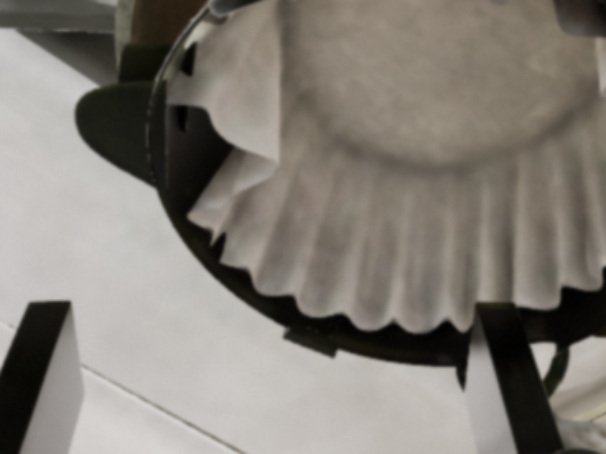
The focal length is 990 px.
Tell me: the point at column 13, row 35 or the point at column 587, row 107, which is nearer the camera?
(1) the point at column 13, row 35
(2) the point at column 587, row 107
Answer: (2)
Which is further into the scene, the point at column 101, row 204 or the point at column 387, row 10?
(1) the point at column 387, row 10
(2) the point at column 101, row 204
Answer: (2)
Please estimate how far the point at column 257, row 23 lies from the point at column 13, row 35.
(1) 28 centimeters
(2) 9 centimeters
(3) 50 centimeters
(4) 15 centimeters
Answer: (4)
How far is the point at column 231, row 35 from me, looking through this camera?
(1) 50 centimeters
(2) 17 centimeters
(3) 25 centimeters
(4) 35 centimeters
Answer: (3)
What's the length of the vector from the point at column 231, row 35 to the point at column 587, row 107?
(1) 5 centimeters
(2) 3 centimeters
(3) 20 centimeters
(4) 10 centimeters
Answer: (4)
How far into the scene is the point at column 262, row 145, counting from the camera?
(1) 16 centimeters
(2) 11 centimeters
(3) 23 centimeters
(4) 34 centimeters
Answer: (3)
